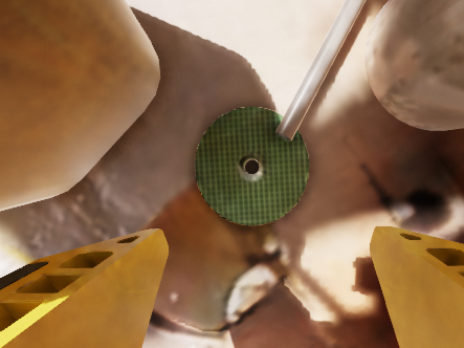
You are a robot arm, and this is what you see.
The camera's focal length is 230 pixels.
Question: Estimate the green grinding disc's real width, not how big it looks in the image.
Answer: About 7.3 cm.

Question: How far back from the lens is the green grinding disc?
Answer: About 14.7 cm.

